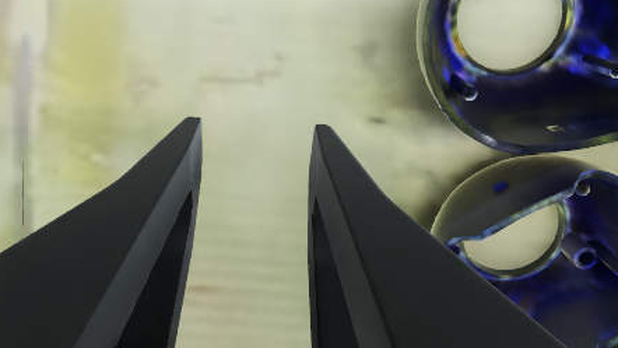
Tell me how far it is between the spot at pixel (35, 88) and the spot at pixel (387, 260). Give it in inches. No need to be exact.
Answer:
6 in.
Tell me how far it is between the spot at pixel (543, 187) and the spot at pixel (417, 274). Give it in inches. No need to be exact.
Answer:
4 in.
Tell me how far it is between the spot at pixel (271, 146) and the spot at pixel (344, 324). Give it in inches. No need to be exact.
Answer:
4 in.
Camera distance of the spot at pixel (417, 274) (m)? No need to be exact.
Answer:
0.07 m.
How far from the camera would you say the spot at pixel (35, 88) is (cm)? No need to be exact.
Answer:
17 cm.
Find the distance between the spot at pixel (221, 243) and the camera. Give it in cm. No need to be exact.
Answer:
20 cm.
